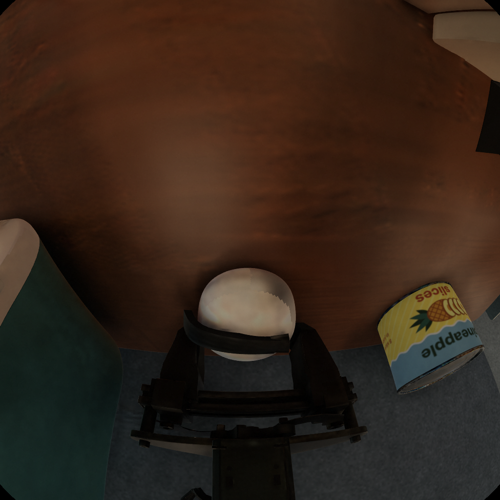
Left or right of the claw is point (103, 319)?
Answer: left
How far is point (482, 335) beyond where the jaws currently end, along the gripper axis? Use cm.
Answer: 1.6
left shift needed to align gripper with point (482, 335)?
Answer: nope
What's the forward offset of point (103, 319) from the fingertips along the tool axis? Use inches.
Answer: 0.3
